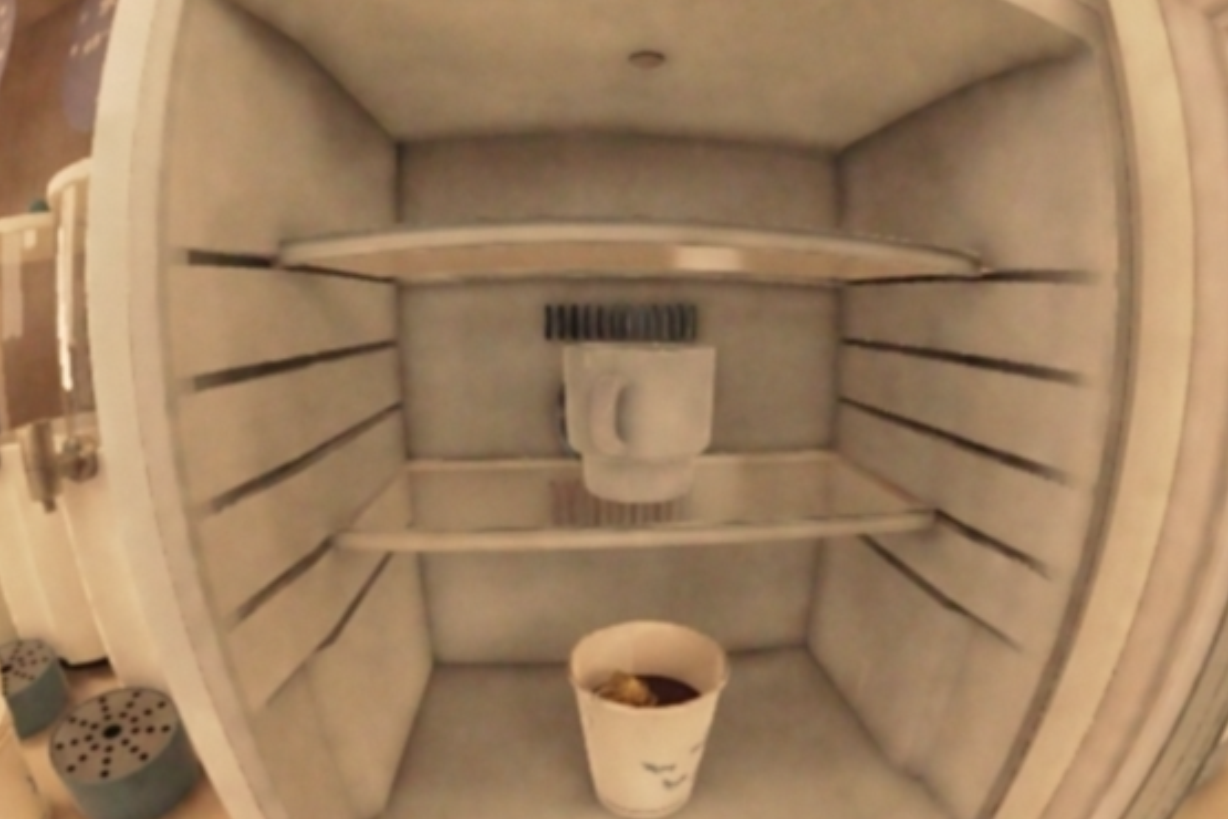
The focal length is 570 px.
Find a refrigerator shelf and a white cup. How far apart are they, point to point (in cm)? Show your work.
Refrigerator shelf: pixel (773, 492), depth ≈ 28.7 cm
White cup: pixel (644, 412), depth ≈ 25.0 cm
Gap across the image ≈ 7.9 cm
Depth gap = 28.7 - 25.0 = 3.7 cm
Distance = sqrt(gap across the image^2 + depth gap^2) = sqrt(7.9^2 + 3.7^2) = 8.7 cm
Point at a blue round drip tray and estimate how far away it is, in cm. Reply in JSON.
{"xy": [98, 749], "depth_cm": 25.0}
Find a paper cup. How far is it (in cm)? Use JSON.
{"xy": [653, 766], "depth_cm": 23.8}
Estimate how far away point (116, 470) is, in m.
0.133
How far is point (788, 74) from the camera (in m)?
0.214
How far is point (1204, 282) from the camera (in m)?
0.095
